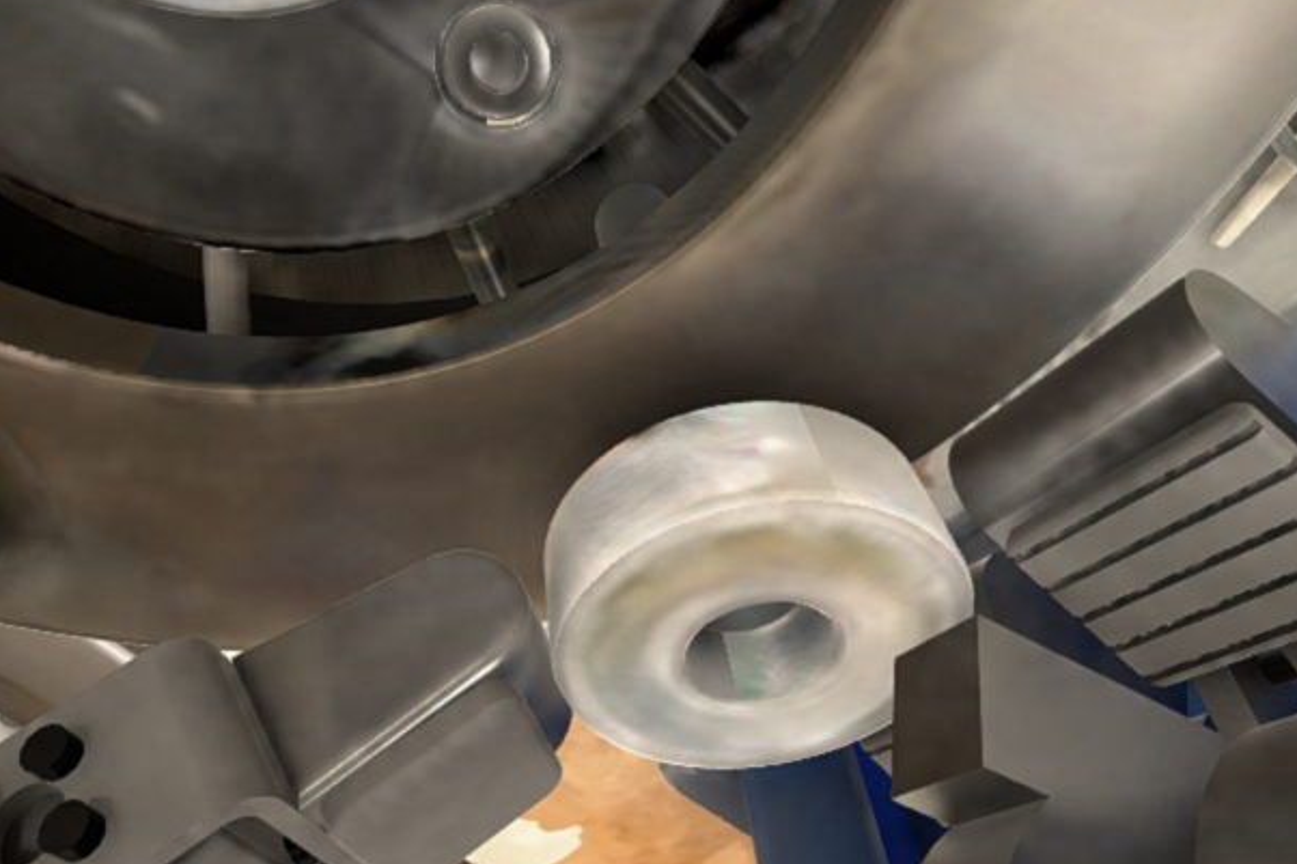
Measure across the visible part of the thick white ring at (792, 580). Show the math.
Physical size ≈ 3.5 cm
Opposite edges: (547, 598), (969, 568)
Size in pixels = √((969 - 547)² + (598 - 568)²) = 423 px
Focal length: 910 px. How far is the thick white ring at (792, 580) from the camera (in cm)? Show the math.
Distance from the camera = focal length · physical size / size in pixels = 910 · 3.5 / 423 = 7.5 cm
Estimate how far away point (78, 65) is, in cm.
8.3
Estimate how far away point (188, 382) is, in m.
0.086
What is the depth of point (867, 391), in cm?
9.3
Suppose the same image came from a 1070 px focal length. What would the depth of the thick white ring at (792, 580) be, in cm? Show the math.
Distance from the camera = focal length · physical size / size in pixels = 1070 · 3.5 / 423 = 8.9 cm
